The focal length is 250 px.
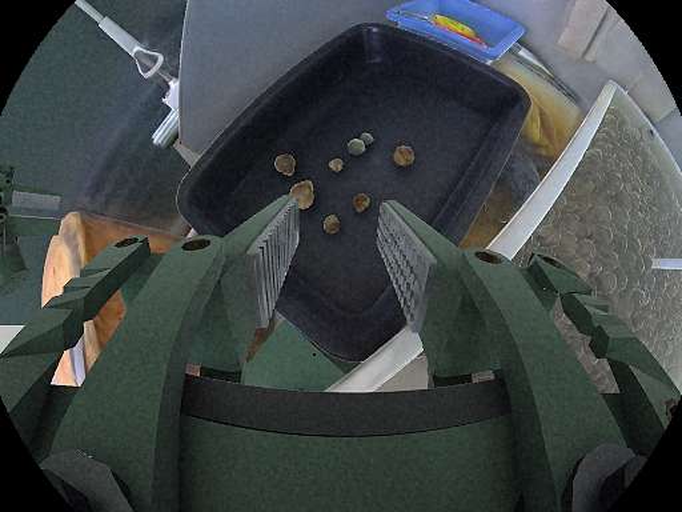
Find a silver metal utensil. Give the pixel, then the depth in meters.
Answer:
[533,66], 0.251 meters

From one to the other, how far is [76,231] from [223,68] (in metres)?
0.583

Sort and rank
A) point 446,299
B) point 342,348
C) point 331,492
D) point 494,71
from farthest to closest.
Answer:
point 494,71
point 342,348
point 446,299
point 331,492

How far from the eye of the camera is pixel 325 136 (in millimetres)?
266

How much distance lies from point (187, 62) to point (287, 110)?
0.418 ft

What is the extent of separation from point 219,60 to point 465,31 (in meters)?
0.402

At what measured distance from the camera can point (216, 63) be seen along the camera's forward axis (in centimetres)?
19.4

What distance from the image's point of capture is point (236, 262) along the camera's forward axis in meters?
0.049

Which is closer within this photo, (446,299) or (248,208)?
(446,299)

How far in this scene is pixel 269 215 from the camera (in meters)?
0.081

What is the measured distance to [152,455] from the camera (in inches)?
0.38

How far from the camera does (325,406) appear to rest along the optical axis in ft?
0.070

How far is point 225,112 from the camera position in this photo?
0.255 m

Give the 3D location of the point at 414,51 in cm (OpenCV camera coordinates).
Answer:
(9.4, -25.9, 23.9)

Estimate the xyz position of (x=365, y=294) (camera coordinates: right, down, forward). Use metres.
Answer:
(0.022, 0.034, 0.226)

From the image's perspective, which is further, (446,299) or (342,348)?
(342,348)

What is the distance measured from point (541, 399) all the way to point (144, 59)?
2.961 feet

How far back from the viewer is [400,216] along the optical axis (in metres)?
0.091
